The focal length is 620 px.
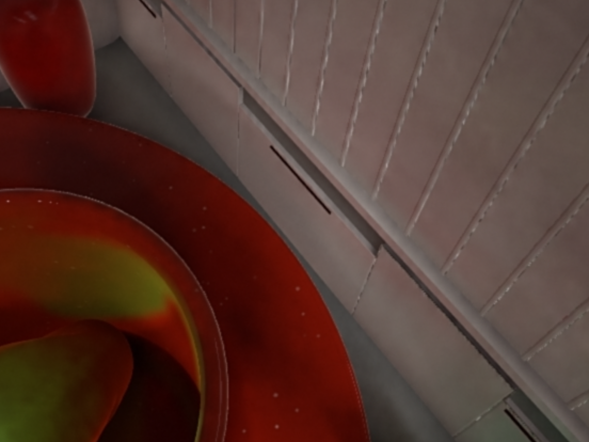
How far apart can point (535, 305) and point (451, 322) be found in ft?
0.093

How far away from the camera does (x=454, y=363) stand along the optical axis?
6.78 inches

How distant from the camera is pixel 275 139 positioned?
0.657 ft

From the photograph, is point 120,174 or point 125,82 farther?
point 125,82

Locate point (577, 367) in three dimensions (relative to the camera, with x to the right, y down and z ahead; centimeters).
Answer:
(5.9, 3.1, 13.6)

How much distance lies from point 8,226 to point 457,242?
0.102 m

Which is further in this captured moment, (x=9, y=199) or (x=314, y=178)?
(x=314, y=178)

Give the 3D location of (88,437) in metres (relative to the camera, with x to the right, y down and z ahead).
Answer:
(-0.045, 0.047, 0.128)

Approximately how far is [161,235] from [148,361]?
1.65 inches

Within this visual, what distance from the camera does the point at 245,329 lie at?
18.9cm

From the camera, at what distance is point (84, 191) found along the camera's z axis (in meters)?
0.212

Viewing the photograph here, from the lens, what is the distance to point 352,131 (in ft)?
0.536

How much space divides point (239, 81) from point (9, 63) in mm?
87

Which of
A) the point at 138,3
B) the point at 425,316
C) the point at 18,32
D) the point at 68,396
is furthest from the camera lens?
the point at 138,3

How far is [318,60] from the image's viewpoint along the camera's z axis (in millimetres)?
160

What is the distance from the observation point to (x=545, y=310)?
0.136 metres

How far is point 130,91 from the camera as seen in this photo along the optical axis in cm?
26.3
